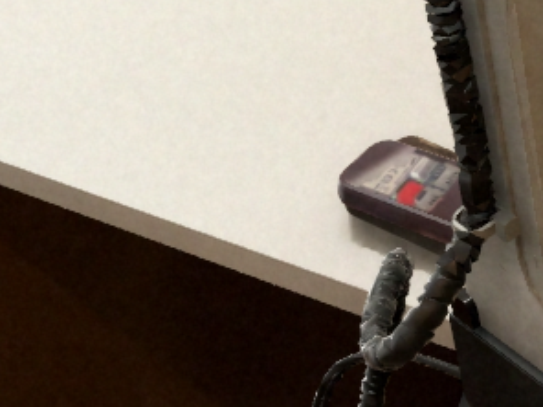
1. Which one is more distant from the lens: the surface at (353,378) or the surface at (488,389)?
surface at (353,378)
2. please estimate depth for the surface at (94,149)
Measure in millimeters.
1008
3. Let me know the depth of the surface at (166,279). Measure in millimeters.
1376
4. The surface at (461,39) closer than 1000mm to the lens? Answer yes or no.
Yes.
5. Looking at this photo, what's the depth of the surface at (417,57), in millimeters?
1021
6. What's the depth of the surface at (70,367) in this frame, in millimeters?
1317
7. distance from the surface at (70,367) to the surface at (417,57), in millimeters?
423
